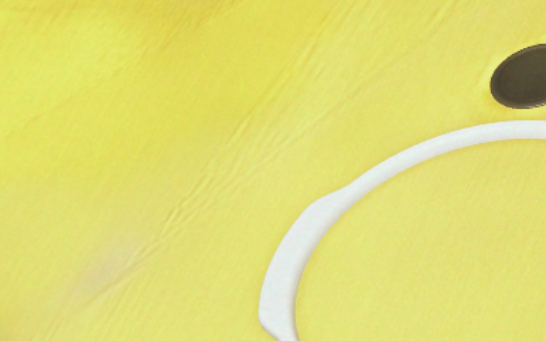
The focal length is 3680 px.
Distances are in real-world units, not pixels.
(1) Determine the distance from the point at (314, 208) to the point at (478, 129). Reply in plain English.
Solution: The distance from the point at (314, 208) to the point at (478, 129) is 0.11 metres.
(2) How far back from the lens is the point at (521, 91)? Reply in plain English.
Solution: In camera coordinates, the point at (521, 91) has a depth of 2.19 metres.
(3) Camera-to-point at (314, 208) range? Reply in plain English.
Solution: The point at (314, 208) lies at roughly 2.16 metres from the camera.
(4) Estimate the distance from the camera to the point at (275, 326). Reply in plain English.
Solution: Measured from the camera, the point at (275, 326) is 2.10 metres away.
